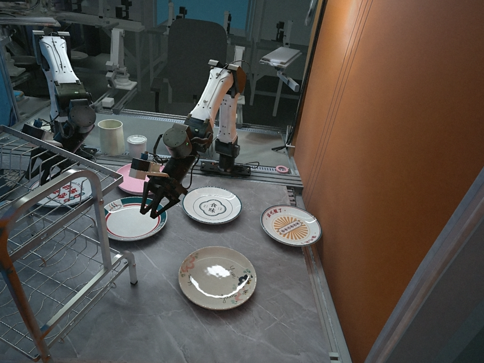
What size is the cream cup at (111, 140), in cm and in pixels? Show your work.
Physical size ≈ 15.0 cm
Edges: (109, 119), (113, 156)
Apparent size = sqrt((113 - 109)^2 + (156 - 119)^2) = 37 px
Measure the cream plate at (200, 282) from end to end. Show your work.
Physical size ≈ 19.8 cm
Edges: (178, 278), (256, 278)
Apparent size = 256 - 178 = 78 px
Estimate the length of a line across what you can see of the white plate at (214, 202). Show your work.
Physical size ≈ 19.8 cm
Edges: (181, 205), (241, 205)
Apparent size = 241 - 181 = 60 px
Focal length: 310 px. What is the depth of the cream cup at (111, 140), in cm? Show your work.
Depth = focal length * physical size / apparent size = 310 * 15.0 / 37 = 125.7 cm
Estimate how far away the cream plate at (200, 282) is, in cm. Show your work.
Depth = focal length * physical size / apparent size = 310 * 19.8 / 78 = 78.7 cm
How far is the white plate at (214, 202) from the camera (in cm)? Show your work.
Depth = focal length * physical size / apparent size = 310 * 19.8 / 60 = 102.3 cm
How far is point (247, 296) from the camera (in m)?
0.753
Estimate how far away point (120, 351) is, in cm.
63.2
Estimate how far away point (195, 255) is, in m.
0.842
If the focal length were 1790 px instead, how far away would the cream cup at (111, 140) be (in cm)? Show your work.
Depth = focal length * physical size / apparent size = 1790 * 15.0 / 37 = 725.7 cm
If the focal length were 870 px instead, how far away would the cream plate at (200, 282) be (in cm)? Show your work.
Depth = focal length * physical size / apparent size = 870 * 19.8 / 78 = 220.8 cm
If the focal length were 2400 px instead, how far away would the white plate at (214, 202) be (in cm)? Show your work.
Depth = focal length * physical size / apparent size = 2400 * 19.8 / 60 = 792.0 cm
